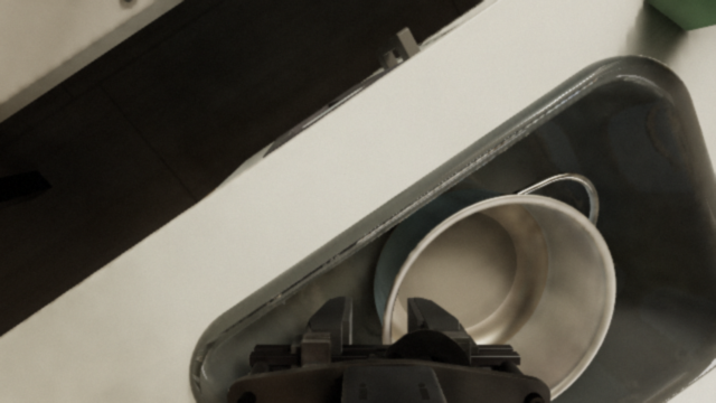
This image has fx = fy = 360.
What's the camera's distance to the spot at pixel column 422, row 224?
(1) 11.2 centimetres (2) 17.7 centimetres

2

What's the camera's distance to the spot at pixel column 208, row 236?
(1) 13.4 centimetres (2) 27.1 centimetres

1

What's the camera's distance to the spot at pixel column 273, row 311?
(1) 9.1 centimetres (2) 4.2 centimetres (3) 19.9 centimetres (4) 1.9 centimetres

3

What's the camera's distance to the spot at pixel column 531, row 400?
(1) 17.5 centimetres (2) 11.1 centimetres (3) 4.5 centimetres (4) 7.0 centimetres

2

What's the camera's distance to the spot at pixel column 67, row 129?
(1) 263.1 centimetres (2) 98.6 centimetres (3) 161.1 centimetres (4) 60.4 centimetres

4

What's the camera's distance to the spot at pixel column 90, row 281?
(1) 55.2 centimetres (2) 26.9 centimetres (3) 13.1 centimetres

3

